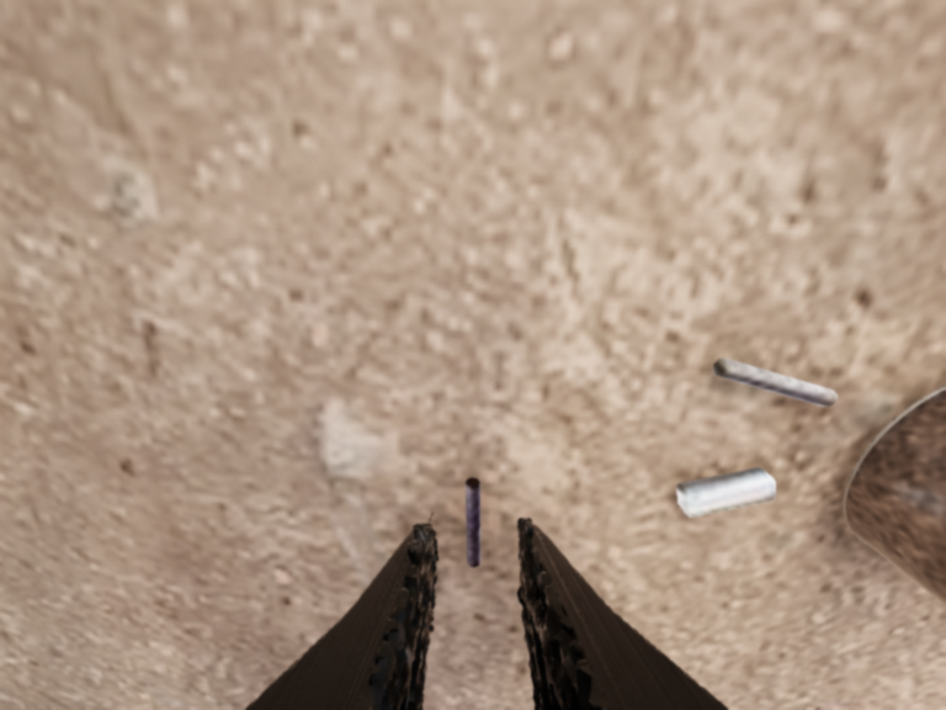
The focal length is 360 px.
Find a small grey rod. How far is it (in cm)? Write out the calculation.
Pixel: (756, 379)
Opposite edges: (713, 364), (836, 400)
Size in pixels = √((836 - 713)² + (400 - 364)²) = 128 px
Actual size ≈ 3.0 cm
Depth = focal length × actual size / size in pixels = 360 × 3.0 / 128 = 8.4 cm
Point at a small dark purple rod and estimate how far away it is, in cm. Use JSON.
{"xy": [476, 519], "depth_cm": 9.6}
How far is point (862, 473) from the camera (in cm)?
9.3
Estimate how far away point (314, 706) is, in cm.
3.9
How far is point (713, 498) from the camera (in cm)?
9.2
